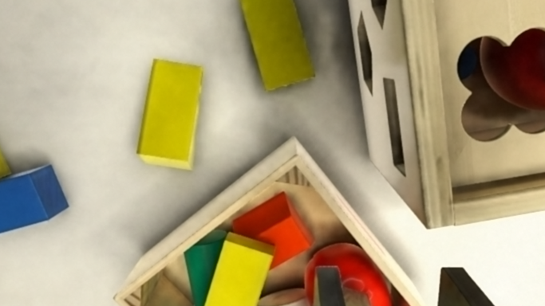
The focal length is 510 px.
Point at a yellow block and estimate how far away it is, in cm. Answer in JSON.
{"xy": [246, 277], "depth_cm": 30.0}
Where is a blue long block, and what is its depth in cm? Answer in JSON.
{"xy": [23, 196], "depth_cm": 30.3}
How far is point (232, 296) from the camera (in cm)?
30.4
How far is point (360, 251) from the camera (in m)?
0.32
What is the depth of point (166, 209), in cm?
33.8
